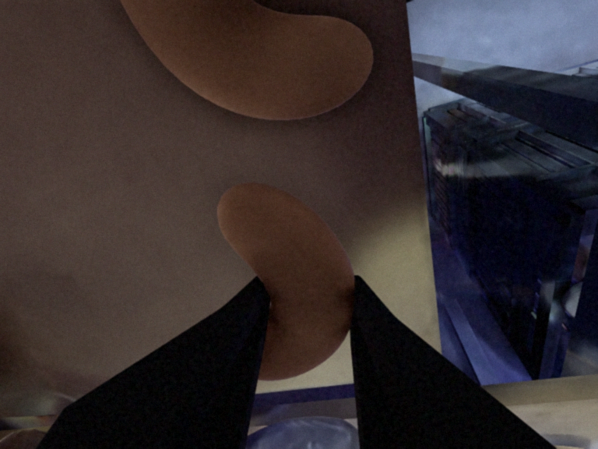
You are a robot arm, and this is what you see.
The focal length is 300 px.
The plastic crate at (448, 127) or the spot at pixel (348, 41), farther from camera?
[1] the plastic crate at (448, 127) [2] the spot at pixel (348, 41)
1
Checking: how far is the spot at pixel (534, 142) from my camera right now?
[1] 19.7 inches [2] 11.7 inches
1
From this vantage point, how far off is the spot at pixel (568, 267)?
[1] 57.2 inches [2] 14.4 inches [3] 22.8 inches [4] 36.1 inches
2
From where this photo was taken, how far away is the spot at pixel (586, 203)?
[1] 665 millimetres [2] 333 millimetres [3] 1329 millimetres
2
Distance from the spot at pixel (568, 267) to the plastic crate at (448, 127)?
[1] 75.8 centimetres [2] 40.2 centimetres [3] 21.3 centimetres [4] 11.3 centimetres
2
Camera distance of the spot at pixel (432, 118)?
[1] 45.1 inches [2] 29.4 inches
2
